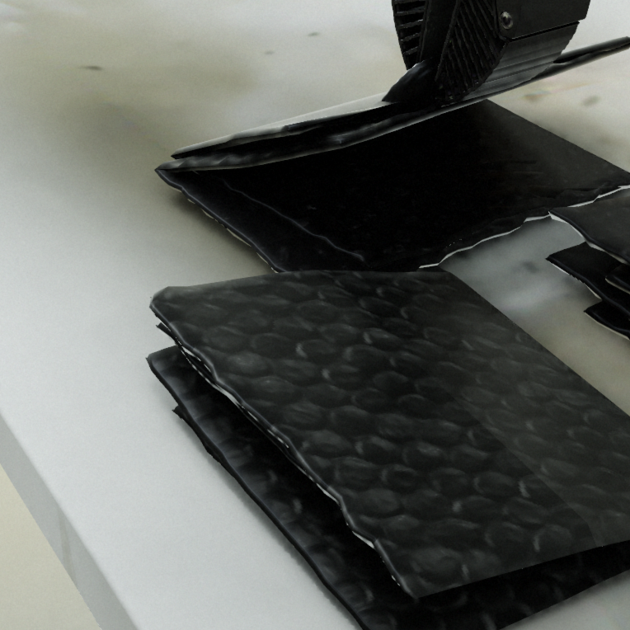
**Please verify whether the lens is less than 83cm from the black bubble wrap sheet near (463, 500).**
Yes

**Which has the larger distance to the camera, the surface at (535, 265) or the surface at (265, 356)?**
surface at (535, 265)

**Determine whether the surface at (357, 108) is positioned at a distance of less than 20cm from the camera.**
No

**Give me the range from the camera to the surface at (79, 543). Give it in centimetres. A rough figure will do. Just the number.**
41

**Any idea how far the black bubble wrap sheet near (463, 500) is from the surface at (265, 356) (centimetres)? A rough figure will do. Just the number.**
7

